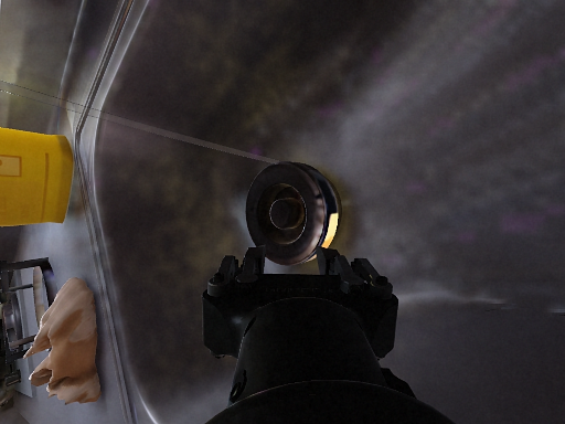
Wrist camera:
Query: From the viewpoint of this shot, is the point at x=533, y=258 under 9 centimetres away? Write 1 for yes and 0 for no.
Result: 0
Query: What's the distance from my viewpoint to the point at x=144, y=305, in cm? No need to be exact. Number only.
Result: 32
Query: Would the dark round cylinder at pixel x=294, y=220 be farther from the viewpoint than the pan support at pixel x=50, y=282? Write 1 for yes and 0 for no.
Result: 0
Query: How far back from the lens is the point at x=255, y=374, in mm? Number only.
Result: 64
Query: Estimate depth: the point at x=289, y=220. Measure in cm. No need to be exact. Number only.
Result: 34
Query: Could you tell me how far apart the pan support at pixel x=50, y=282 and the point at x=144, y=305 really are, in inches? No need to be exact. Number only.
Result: 13
